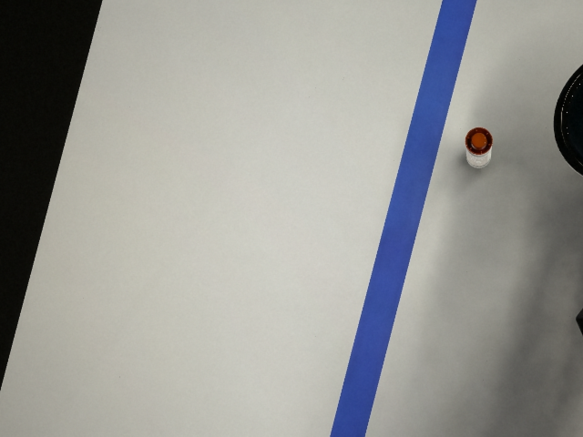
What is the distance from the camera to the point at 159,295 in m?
1.705

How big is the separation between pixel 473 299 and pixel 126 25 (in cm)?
31.6

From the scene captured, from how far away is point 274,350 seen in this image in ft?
5.565

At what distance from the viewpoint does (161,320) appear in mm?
1704

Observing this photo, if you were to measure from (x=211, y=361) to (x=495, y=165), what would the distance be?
244mm

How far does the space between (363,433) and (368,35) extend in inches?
11.11

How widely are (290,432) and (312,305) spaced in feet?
0.300

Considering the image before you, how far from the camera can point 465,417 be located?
1683 mm

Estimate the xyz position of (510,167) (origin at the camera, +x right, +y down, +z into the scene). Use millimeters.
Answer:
(155, -36, 1691)

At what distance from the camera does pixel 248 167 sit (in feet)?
5.596

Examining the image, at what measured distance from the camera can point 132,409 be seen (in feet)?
5.582

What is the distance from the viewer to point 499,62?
5.566 ft

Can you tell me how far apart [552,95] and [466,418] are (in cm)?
23.6

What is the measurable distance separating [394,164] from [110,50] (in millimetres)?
220

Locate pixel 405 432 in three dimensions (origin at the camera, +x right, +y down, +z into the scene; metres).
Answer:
(0.080, 0.151, 1.686)

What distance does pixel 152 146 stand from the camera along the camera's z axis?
1.712 m

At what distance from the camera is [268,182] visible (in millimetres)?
1704

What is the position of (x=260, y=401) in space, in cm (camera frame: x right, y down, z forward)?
(-2.2, 13.0, 169.5)
